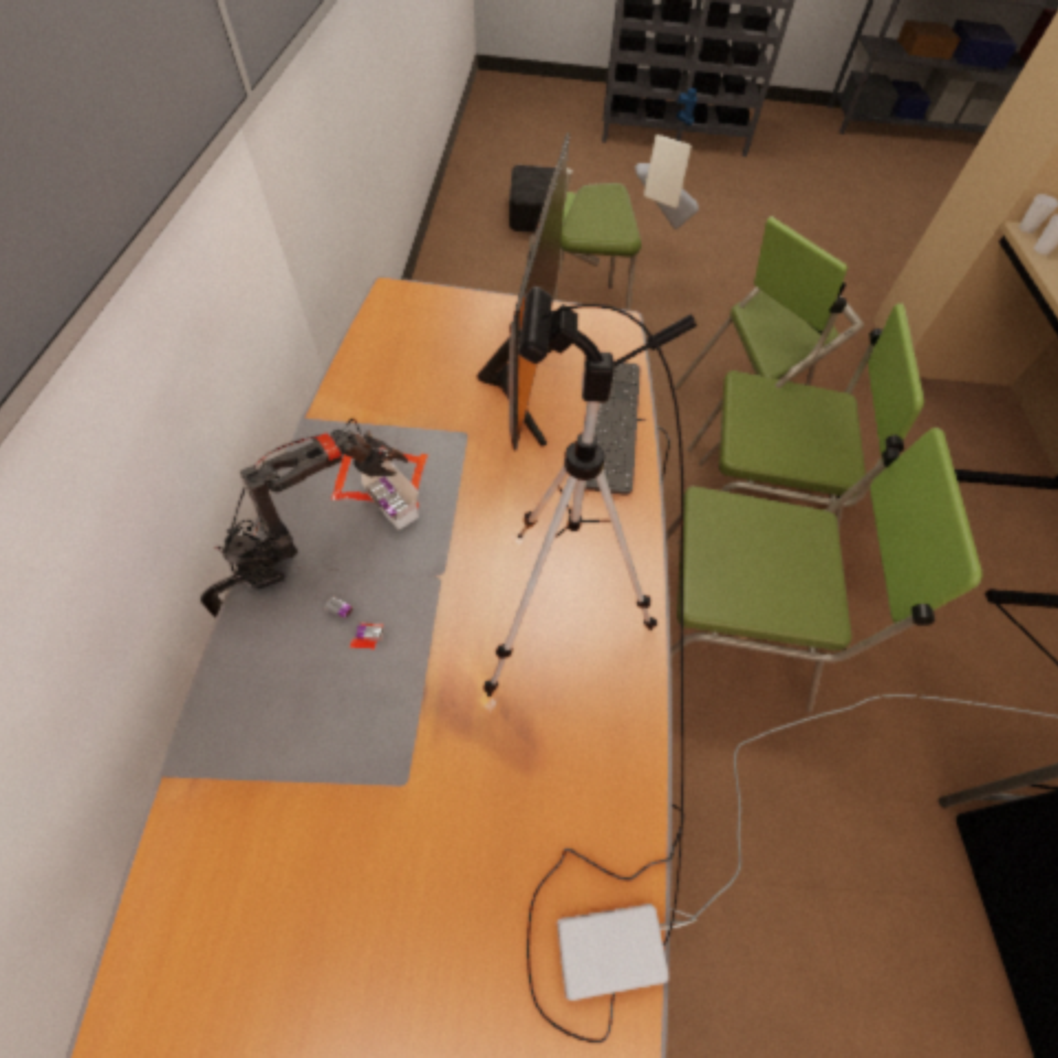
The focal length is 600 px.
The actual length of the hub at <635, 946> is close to 15.0 cm.
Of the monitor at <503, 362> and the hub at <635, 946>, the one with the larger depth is the monitor.
